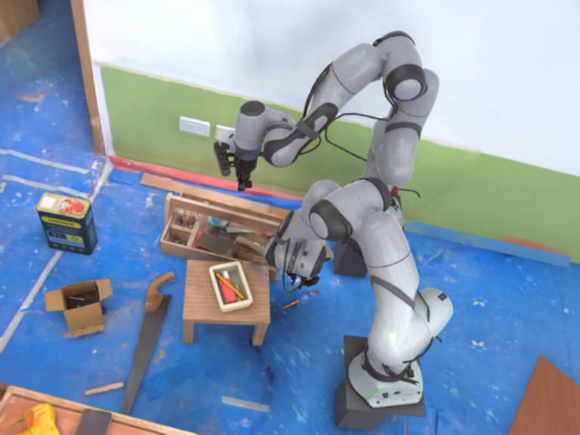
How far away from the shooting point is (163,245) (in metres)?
2.066

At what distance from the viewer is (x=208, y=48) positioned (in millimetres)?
1862

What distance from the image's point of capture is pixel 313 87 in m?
1.429

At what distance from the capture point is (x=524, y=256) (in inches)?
95.52

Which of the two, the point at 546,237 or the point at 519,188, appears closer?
the point at 519,188

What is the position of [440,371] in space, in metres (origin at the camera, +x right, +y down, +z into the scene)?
(0.569, 0.584, 2.007)

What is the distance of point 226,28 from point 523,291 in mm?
1642

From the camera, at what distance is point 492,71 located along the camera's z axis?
177.4 centimetres

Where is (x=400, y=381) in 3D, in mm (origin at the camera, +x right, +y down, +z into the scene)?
(307, 453, 1472)

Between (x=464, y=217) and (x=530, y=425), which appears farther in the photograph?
(x=464, y=217)

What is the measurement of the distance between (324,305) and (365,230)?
937 mm

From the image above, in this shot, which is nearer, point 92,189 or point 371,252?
point 371,252

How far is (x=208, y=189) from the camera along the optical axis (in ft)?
7.643

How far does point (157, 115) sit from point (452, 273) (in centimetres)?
140.9

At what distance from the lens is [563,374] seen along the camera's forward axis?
6.853 ft

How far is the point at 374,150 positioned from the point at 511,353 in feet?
3.478

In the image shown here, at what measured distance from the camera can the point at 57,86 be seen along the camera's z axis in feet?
8.435
